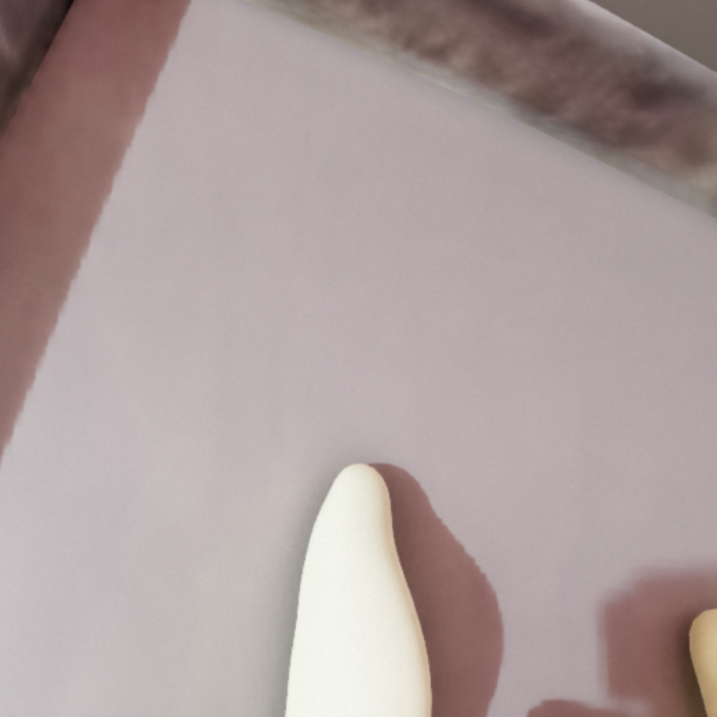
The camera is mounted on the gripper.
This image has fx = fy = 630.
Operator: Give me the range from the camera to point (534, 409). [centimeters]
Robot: The distance from the camera to point (534, 409) is 16.1 cm.
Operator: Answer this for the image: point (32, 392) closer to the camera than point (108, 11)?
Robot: Yes
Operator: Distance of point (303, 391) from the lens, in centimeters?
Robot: From the lens, point (303, 391) is about 13.8 cm away.
